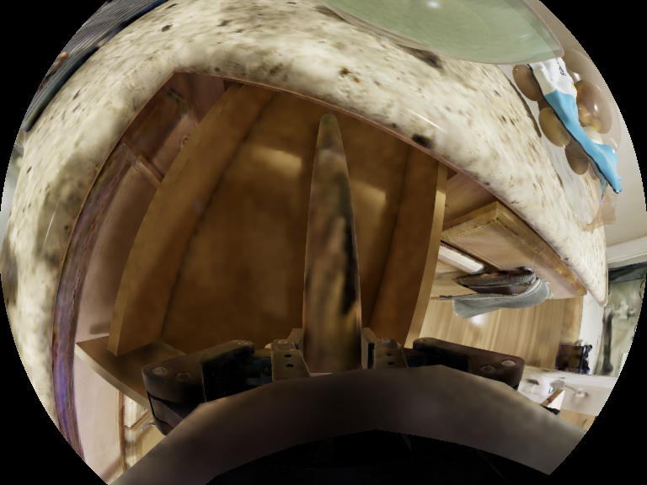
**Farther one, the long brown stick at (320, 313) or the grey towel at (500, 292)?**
The grey towel.

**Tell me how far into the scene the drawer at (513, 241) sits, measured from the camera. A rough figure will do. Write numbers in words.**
Nine inches.

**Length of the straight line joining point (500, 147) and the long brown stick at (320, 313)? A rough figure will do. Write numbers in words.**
Eight inches.

